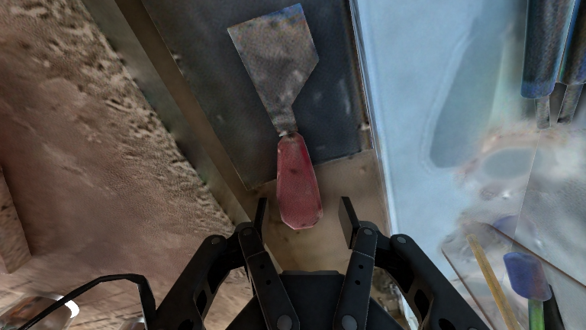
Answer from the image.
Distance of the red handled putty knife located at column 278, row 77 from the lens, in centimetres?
11.1 centimetres
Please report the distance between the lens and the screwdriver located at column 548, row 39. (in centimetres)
9.9 centimetres
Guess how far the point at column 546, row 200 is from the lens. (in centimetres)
15.2 centimetres
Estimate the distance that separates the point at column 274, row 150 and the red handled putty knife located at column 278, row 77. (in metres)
0.054 metres
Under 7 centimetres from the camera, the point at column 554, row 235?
No
